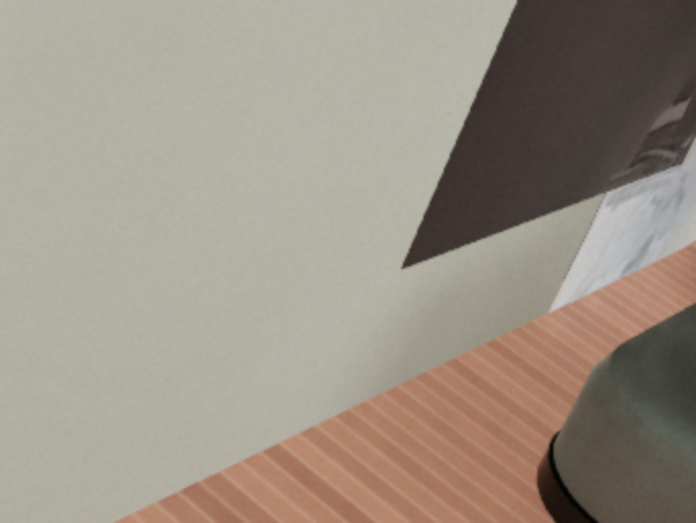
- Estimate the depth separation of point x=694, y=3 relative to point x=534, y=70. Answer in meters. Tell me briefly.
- Just about 0.33 m.
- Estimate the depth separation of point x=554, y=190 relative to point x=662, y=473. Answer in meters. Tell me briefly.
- Just about 0.44 m.
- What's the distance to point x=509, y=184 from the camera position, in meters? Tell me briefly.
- About 2.24 m.
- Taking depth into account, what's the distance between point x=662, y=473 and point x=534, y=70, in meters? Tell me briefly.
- My estimate is 0.54 m.
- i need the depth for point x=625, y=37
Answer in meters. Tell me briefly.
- Point x=625, y=37 sits about 2.27 m away.
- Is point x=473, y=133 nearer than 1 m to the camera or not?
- no
